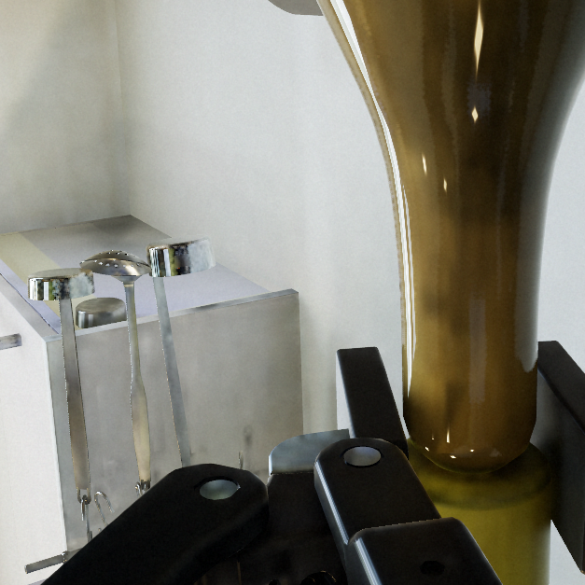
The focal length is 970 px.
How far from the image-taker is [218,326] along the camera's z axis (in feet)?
3.97

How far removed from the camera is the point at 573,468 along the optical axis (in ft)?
0.46

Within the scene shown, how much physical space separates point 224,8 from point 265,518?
1251mm

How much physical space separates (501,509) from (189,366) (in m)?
1.08

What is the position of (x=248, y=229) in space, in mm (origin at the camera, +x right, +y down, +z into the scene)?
(-61, -89, 1352)

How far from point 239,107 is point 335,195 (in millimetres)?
260

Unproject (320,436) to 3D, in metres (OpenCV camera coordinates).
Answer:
(0.004, 0.021, 0.141)

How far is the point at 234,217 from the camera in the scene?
1386mm

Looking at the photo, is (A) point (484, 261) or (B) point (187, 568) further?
(A) point (484, 261)

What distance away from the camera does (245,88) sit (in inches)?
50.44

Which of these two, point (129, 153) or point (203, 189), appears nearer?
point (203, 189)

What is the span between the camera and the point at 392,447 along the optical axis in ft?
0.41

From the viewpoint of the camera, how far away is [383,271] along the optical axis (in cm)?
106.7

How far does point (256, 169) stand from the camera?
4.257 ft

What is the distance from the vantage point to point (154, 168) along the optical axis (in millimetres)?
1639

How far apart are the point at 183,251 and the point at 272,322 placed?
24.6 cm
